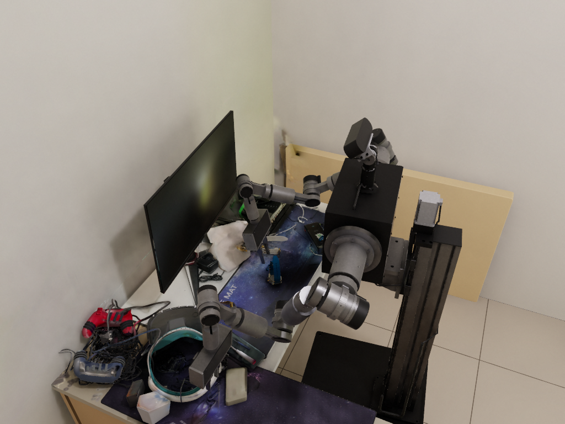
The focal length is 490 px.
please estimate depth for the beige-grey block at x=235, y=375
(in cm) 157 cm.
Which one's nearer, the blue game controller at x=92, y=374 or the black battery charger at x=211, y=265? The blue game controller.
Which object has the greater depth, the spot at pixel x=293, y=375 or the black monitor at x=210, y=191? The spot at pixel x=293, y=375.
